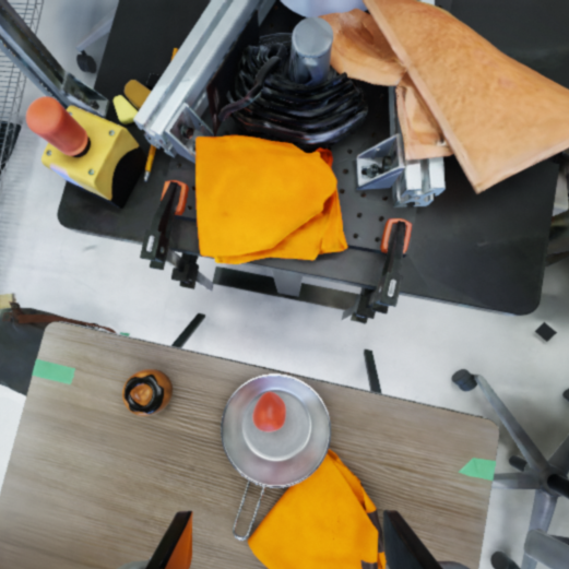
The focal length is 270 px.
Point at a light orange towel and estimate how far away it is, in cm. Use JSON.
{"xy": [461, 69], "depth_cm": 26.2}
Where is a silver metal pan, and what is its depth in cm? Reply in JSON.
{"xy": [273, 450], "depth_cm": 36.0}
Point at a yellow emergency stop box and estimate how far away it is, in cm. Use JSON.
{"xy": [109, 174], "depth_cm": 31.4}
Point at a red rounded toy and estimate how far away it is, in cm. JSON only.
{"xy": [267, 421], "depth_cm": 32.4}
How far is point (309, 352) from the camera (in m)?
1.053
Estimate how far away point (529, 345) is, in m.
0.997
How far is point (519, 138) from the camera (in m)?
0.261
